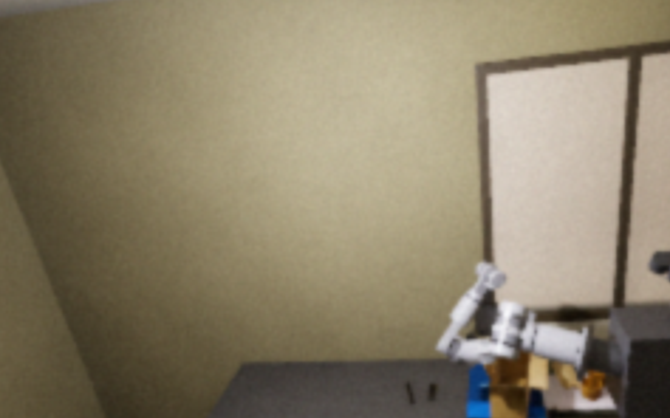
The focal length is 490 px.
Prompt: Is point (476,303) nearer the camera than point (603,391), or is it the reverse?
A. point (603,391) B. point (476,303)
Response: B

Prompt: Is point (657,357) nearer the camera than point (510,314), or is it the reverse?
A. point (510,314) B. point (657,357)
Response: B

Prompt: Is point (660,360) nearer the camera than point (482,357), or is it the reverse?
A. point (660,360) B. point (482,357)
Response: A

